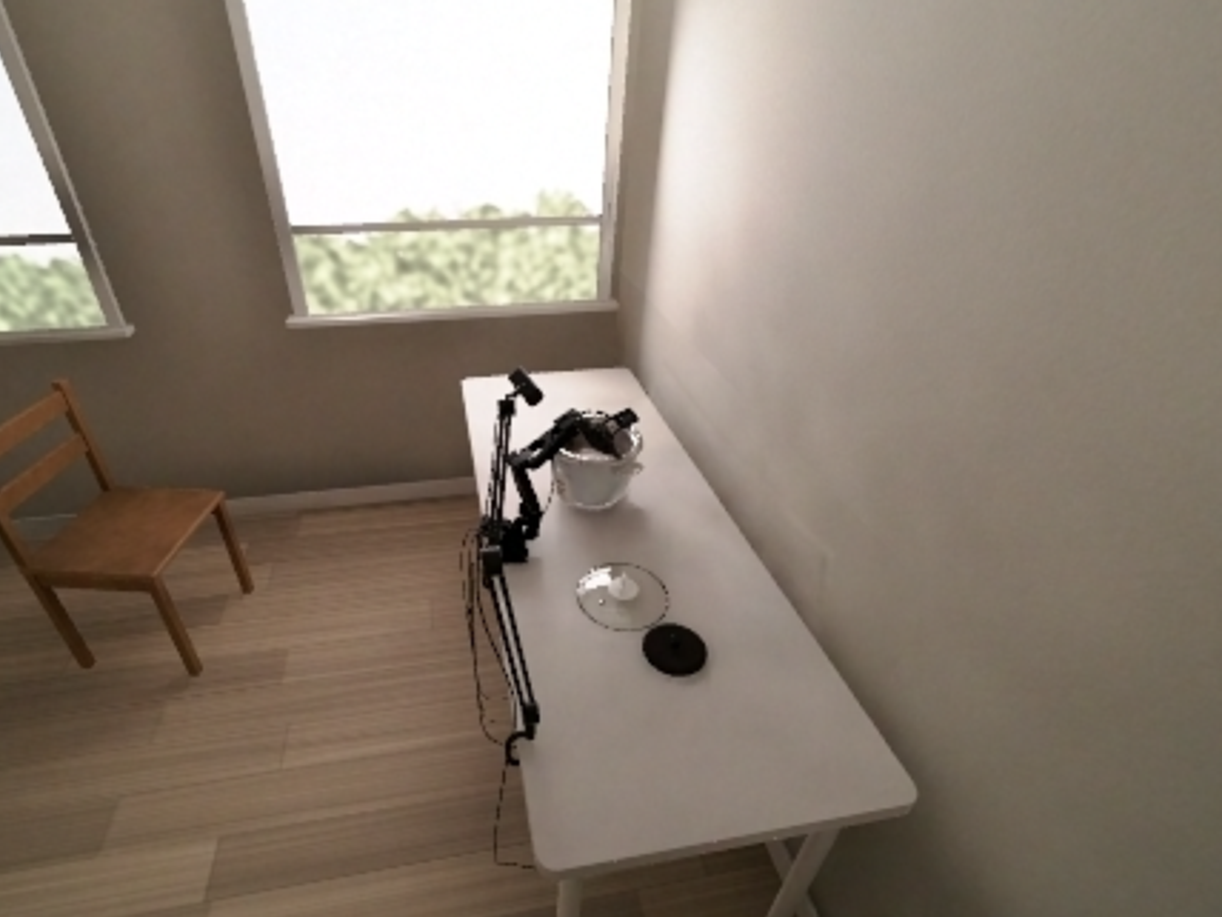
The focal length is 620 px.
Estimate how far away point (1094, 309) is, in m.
0.689
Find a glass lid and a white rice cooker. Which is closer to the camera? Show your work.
Glass lid: at (640, 595), depth ~ 128.9 cm
White rice cooker: at (581, 492), depth ~ 148.3 cm
Depths: 128.9 < 148.3
Answer: glass lid
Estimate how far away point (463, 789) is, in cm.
170.4
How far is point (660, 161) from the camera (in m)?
1.891
